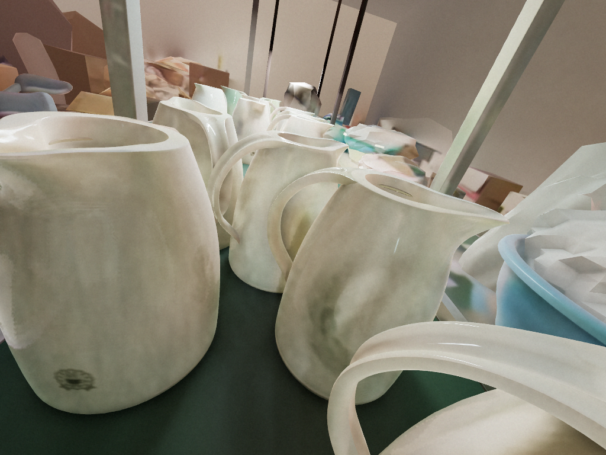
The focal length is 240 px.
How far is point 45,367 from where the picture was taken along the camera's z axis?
0.485ft

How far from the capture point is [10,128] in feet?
0.373

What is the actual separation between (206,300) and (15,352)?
11.4 cm

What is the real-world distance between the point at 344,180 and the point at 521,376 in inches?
6.00

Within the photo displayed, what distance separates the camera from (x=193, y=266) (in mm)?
170

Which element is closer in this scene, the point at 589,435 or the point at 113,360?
the point at 589,435

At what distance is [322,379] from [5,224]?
0.236 metres

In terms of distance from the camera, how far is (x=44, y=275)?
0.123m

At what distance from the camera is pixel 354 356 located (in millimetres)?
126

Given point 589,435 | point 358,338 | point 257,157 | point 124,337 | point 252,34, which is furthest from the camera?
point 252,34

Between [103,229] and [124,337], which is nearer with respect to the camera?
[103,229]

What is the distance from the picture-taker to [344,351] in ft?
0.627

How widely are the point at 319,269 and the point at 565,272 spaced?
32.6 cm

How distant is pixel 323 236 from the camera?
0.639ft

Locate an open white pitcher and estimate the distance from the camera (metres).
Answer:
[366, 291], 0.172 metres

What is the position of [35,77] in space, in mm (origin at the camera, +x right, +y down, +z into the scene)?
(-1333, -744, 1175)

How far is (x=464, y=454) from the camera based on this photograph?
85mm

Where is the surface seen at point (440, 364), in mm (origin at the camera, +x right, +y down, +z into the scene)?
(45, 45, 78)
